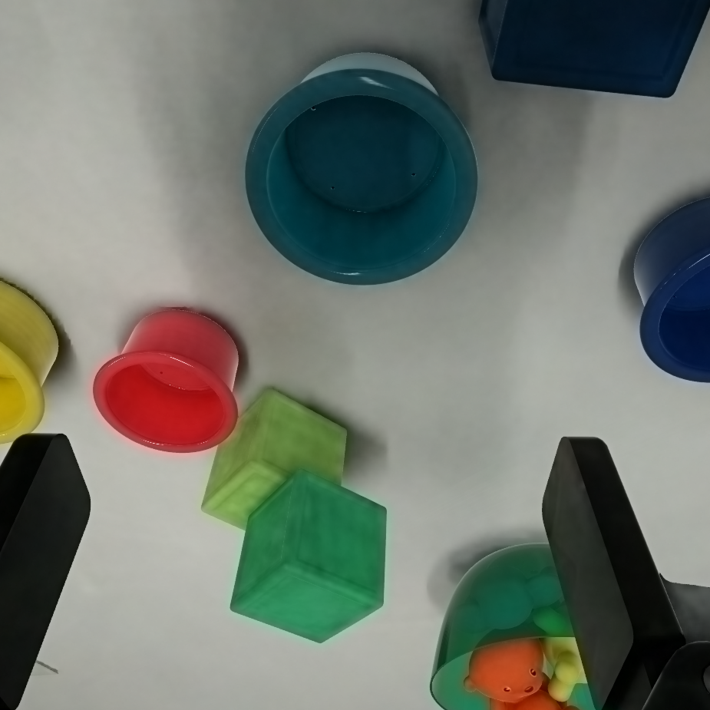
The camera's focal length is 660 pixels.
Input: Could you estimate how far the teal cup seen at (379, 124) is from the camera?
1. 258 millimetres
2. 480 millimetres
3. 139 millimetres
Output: 1
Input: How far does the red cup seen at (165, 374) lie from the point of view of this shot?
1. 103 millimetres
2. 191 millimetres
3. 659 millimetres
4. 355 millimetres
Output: 4
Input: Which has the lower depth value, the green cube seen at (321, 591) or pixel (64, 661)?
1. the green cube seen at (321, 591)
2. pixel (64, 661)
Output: 1
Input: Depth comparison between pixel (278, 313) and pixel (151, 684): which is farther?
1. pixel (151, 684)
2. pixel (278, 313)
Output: 1
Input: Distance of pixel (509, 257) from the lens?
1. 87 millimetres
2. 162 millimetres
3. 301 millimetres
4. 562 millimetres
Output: 3
